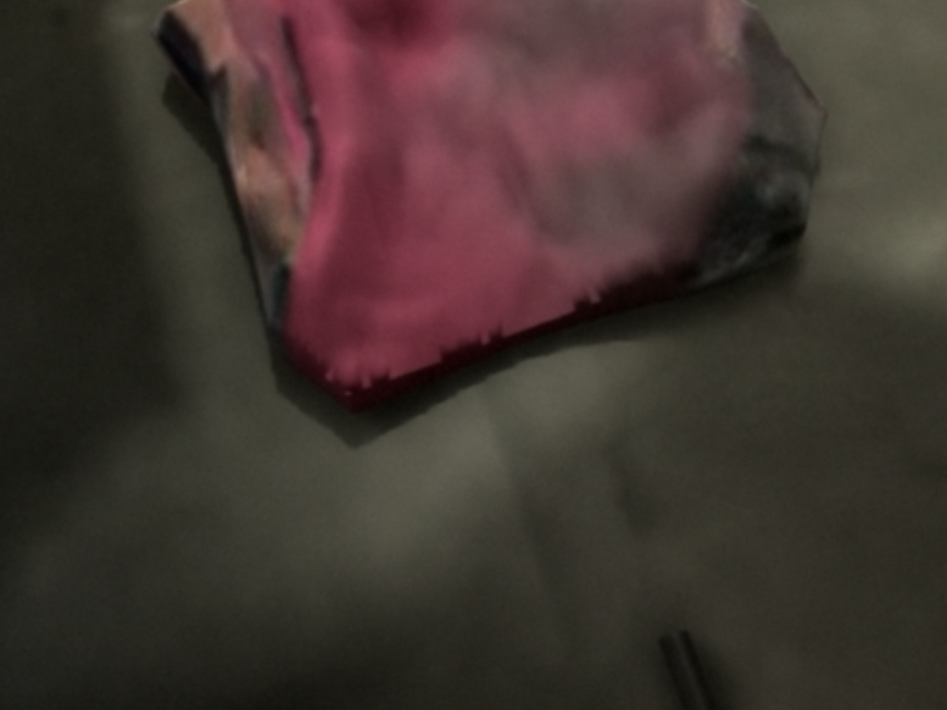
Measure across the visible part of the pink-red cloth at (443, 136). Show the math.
Physical size ~ 17.5 cm
Opposite edges: (240, 207), (767, 23)
Apparent size = sqrt((767 - 240)**2 + (207 - 23)**2) = 558 px
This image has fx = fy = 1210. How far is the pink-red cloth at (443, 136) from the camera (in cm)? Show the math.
Distance from the camera = focal length * physical size / apparent size = 1210 * 17.5 / 558 = 37.9 cm
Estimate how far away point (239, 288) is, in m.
0.41
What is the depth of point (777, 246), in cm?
38.2
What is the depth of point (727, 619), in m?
0.35
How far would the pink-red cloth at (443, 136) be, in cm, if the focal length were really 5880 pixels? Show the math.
Distance from the camera = focal length * physical size / apparent size = 5880 * 17.5 / 558 = 184.4 cm
